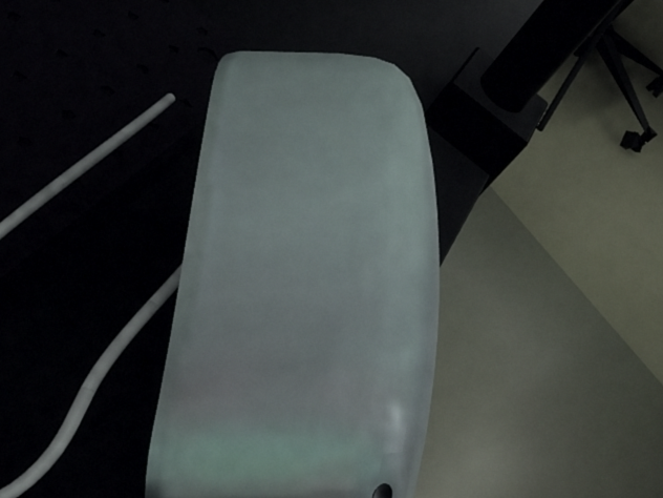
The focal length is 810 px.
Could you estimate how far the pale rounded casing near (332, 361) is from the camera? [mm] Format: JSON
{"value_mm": 228}
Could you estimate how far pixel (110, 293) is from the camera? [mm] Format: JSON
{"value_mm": 323}
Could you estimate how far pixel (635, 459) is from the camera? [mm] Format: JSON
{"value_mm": 1530}
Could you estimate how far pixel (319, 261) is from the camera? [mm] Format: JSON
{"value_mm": 245}
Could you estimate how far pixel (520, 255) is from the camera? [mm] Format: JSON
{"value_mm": 1732}
